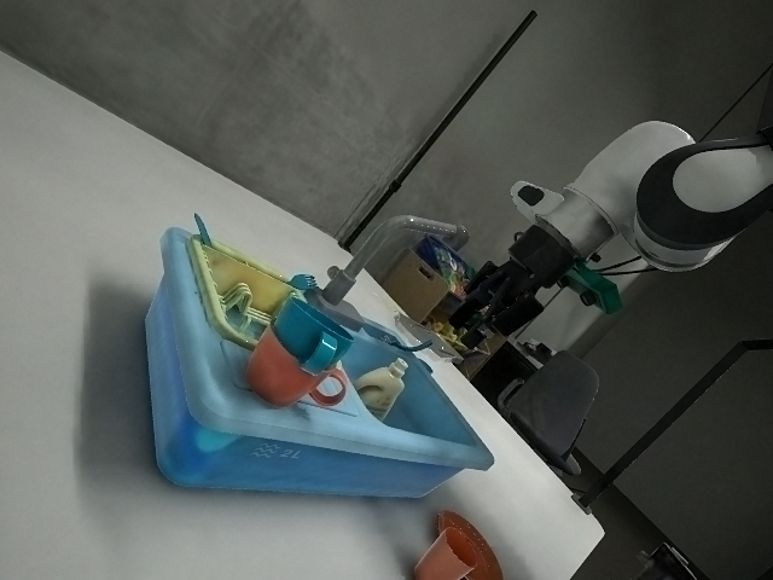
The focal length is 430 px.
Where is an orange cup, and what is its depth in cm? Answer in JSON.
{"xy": [279, 386], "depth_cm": 28.8}
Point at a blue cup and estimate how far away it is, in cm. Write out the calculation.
Location: (297, 317)
Edges: (278, 315), (339, 360)
Span in pixels = sqrt((339 - 278)**2 + (360 - 315)**2) = 76 px
Actual span ~ 5.2 cm
Depth = focal length * actual span / span in pixels = 430 * 5.2 / 76 = 29.4 cm
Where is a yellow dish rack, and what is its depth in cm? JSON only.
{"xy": [236, 270], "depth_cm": 46.5}
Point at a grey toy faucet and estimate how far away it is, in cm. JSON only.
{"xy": [335, 302], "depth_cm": 53.5}
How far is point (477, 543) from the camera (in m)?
0.527
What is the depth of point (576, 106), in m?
2.033
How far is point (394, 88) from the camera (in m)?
1.389
